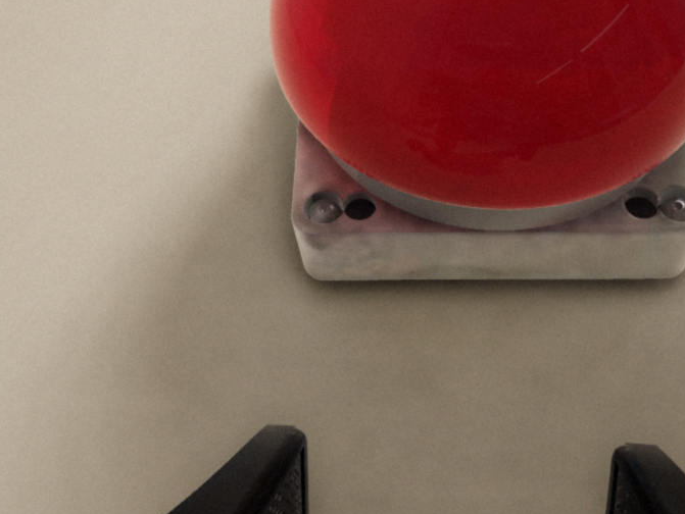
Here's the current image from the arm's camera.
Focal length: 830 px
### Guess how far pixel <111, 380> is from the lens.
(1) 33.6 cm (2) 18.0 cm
2

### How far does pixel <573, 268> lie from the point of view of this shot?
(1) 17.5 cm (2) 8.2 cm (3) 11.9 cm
1

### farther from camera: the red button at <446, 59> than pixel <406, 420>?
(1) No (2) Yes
1

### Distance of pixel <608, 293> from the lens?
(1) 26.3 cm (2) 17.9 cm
2

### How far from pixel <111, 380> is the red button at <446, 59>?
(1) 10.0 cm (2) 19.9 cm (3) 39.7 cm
1

